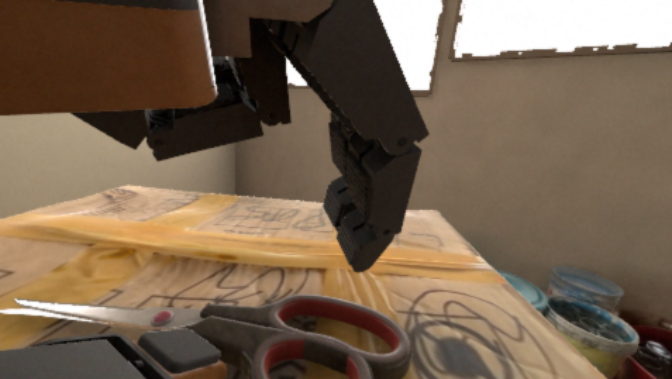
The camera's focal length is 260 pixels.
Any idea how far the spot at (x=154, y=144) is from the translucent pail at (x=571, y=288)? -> A string stretched from the spot at (x=154, y=144) to the translucent pail at (x=571, y=288) would measure 176.4 centimetres.
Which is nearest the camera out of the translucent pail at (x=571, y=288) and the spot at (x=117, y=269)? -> For the translucent pail at (x=571, y=288) versus the spot at (x=117, y=269), closer to the camera is the spot at (x=117, y=269).
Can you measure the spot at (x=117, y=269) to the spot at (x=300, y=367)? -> The direct distance between the spot at (x=117, y=269) and the spot at (x=300, y=367) works out to 14.9 centimetres.
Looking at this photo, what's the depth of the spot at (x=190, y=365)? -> By my estimate, the spot at (x=190, y=365) is 8.2 centimetres from the camera.
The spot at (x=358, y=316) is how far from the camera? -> The z-distance from the camera to the spot at (x=358, y=316) is 13.2 centimetres.
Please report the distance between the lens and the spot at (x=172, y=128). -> The spot at (x=172, y=128) has a depth from the camera of 11.3 centimetres.
